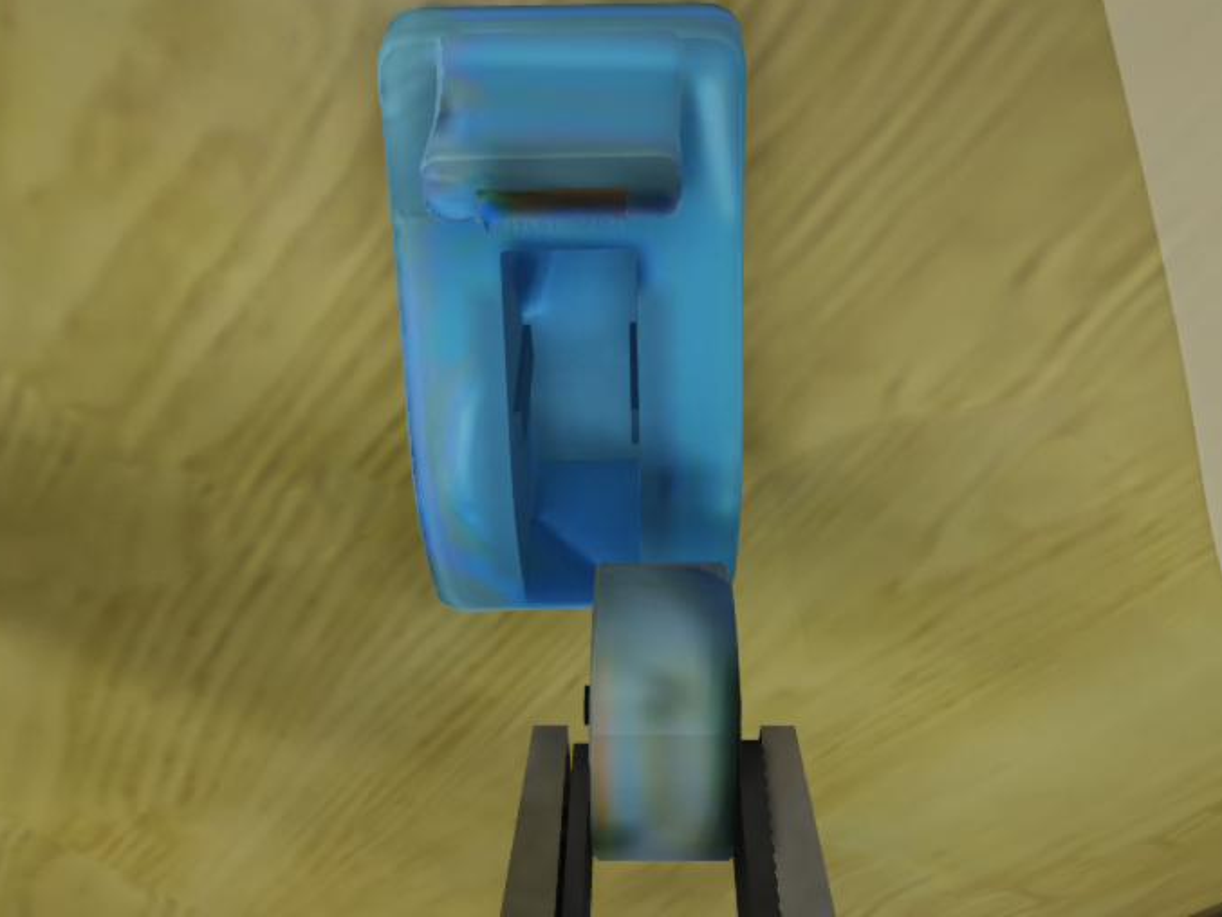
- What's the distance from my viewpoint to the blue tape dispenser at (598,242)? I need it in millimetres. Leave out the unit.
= 148
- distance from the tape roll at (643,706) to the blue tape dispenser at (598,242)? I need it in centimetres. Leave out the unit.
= 6.9
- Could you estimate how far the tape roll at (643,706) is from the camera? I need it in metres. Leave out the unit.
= 0.112
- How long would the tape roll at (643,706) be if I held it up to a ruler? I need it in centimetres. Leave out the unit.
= 3.5
